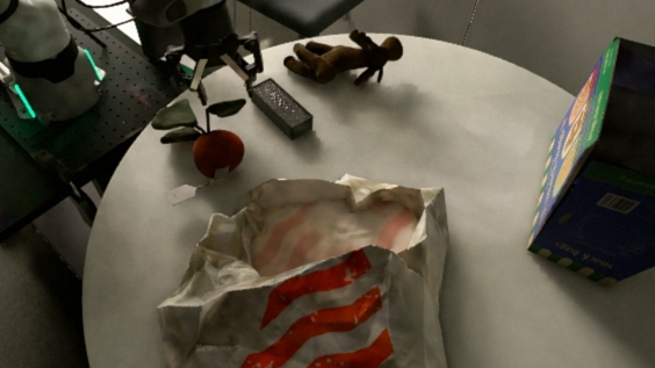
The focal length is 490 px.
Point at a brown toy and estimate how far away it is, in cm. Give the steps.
Location: (321, 59)
Edge pixels: (296, 55), (400, 58)
Span in the image = sqrt((400 - 296)**2 + (58 - 55)**2) = 104 px
True span ~ 19.6 cm
Distance = focal length * true span / span in the image = 490 * 19.6 / 104 = 92.3 cm
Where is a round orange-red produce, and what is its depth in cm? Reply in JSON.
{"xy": [216, 164], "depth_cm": 72.7}
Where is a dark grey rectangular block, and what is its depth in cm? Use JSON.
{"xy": [286, 107], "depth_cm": 83.8}
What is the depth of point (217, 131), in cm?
74.7
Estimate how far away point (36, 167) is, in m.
0.895
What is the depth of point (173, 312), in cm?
57.1
